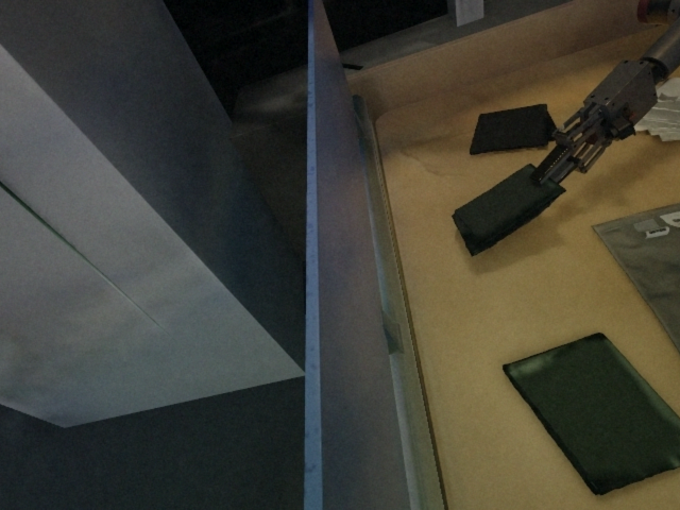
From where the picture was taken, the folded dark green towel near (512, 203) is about 62 cm away.
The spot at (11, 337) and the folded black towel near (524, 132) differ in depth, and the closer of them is the folded black towel near (524, 132).
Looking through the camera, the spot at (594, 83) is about 91 cm away.
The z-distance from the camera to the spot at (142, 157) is 84 cm.
